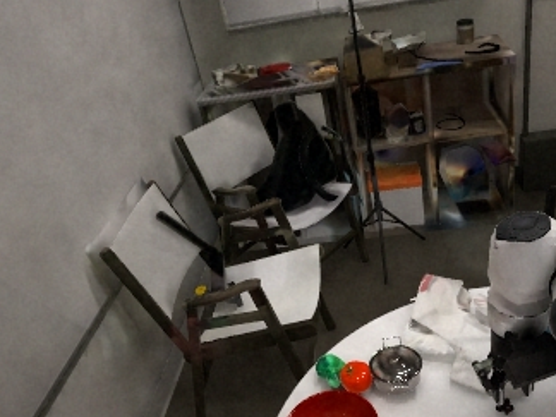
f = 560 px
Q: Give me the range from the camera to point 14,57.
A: 155cm
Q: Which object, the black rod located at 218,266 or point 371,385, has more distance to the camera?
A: the black rod located at 218,266
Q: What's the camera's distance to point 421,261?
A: 259cm
